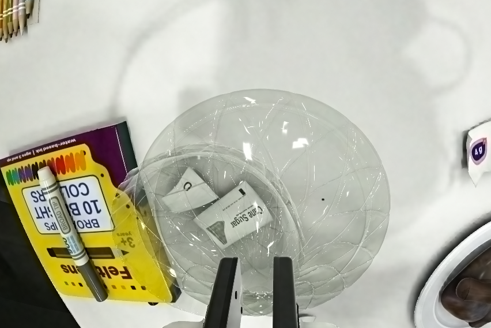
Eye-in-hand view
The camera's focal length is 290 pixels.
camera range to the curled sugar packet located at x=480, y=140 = 18.2 centimeters
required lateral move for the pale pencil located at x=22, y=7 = Left
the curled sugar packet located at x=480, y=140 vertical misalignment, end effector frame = 3.1 centimeters up
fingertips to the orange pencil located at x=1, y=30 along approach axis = 11.2 centimeters
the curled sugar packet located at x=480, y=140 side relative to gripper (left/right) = Right
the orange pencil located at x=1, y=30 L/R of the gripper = Left
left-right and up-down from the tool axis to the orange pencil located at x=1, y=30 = 23.6 centimeters left, 14.2 centimeters up
